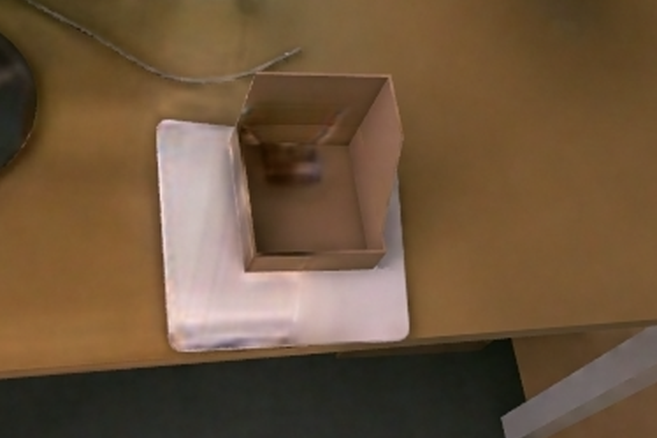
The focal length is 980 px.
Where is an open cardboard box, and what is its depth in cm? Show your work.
Pixel: (331, 197)
Endpoints: (316, 72), (316, 270)
Apparent size = 270 - 72 = 198 px
Real size ≈ 18.7 cm
Depth = focal length × real size / apparent size = 980 × 18.7 / 198 = 92.6 cm
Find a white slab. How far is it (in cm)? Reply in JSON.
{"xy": [357, 308], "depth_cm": 94.3}
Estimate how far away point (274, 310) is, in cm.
92.3
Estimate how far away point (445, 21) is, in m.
1.15
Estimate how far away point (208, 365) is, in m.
1.69
